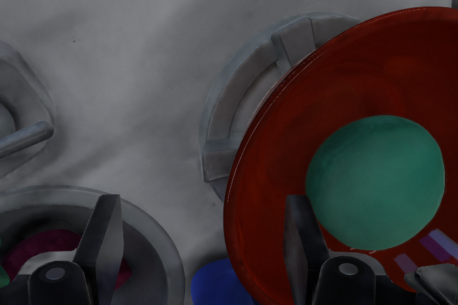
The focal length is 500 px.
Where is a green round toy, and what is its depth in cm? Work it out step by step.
Position in the image: (390, 201)
Edge pixels: (326, 232), (428, 130)
Size in pixels = √((428 − 326)² + (232 − 130)²) = 144 px
Real size ≈ 6.6 cm
Depth = focal length × real size ÷ size in pixels = 500 × 6.6 ÷ 144 = 22.9 cm
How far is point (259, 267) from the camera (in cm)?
24.2
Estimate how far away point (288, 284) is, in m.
0.254
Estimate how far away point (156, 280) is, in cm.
32.9
